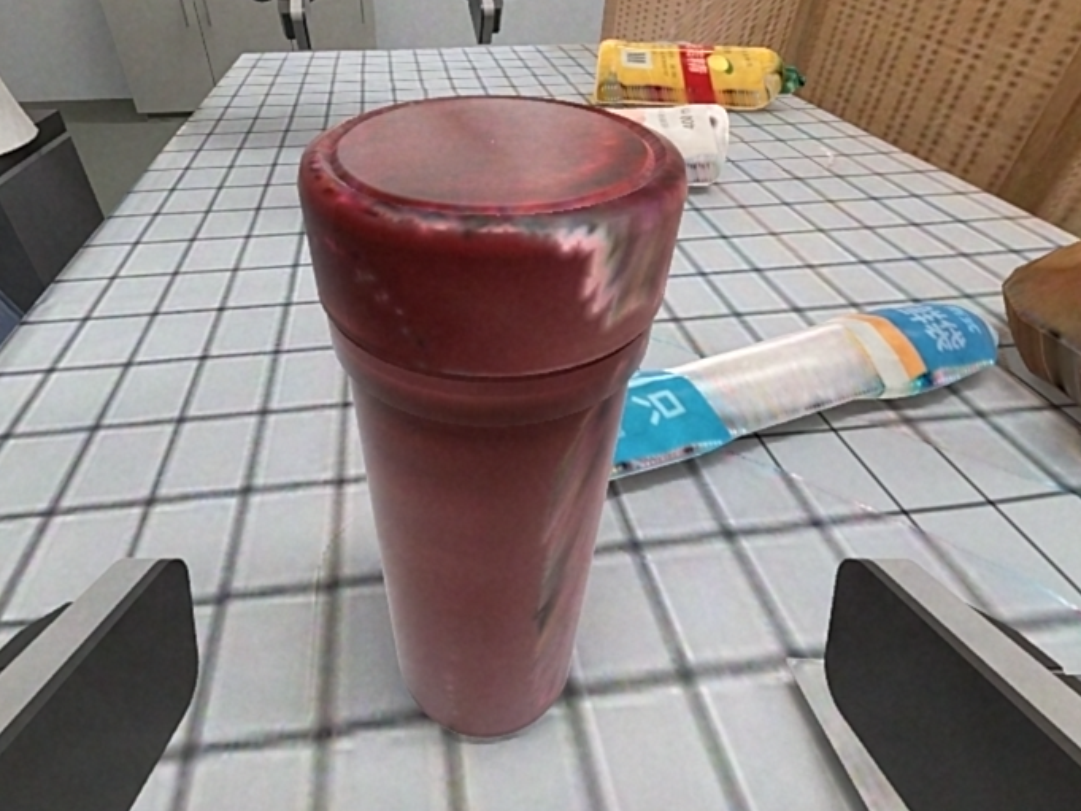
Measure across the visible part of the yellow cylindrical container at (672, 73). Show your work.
True size ~ 20.2 cm
Edges: (597, 70), (783, 79)
Size in the image = sqrt((783 - 597)**2 + (79 - 70)**2) = 186 px
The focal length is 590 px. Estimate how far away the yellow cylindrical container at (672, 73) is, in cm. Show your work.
Distance = focal length * true size / size in the image = 590 * 20.2 / 186 = 64.1 cm
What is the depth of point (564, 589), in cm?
13.3
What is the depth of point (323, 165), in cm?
8.6
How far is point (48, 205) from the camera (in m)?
0.57
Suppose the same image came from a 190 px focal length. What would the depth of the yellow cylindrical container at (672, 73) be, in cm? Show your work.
Distance = focal length * true size / size in the image = 190 * 20.2 / 186 = 20.6 cm
